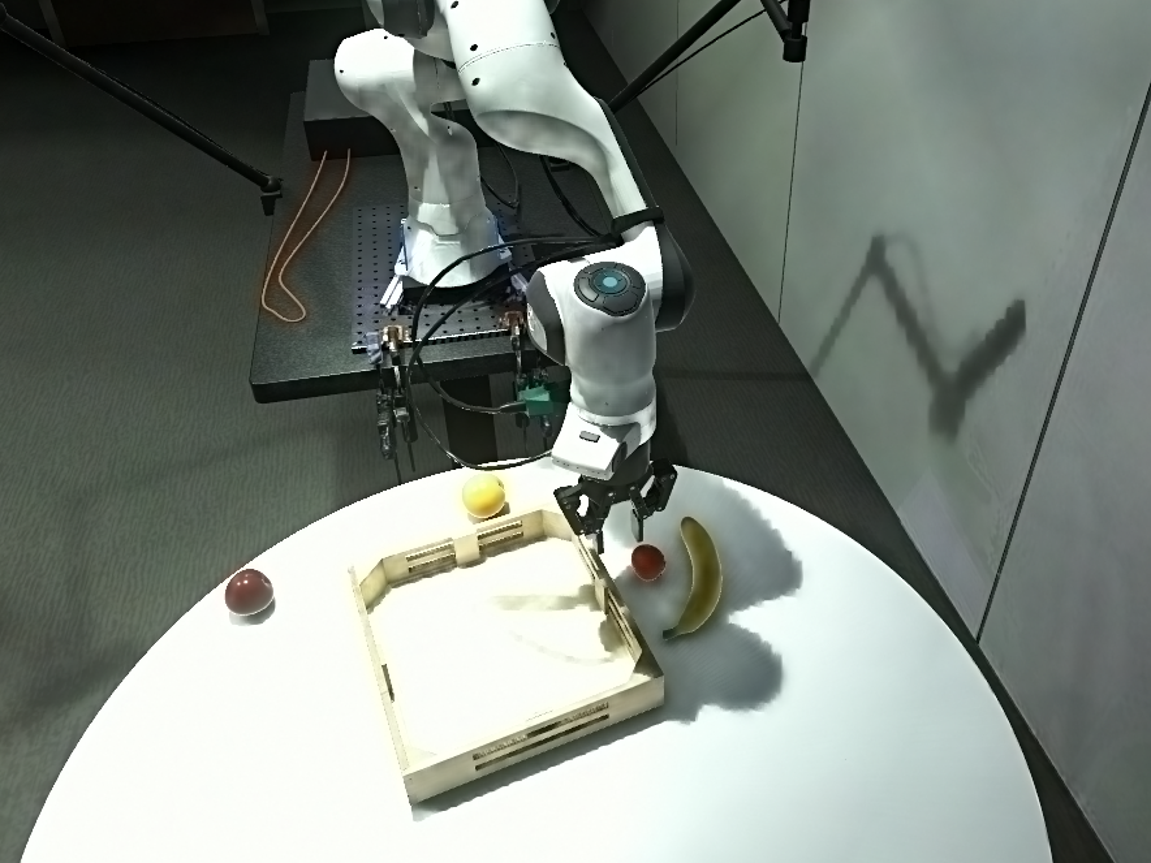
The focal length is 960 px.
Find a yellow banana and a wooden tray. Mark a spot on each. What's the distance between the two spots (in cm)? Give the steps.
Yellow banana: at (698, 605), depth ~ 113.4 cm
Wooden tray: at (514, 654), depth ~ 110.9 cm
Difference in the image plane ~ 21.8 cm
Depth difference = 113.4 - 110.9 = 2.5 cm
Distance = sqrt(difference in the image plane**2 + depth difference**2) = sqrt(21.8**2 + 2.5**2) = 21.9 cm
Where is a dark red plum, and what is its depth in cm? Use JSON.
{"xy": [250, 595], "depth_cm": 112.8}
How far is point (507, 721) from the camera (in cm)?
103.9
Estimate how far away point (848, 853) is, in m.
0.935
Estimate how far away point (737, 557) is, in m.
1.240
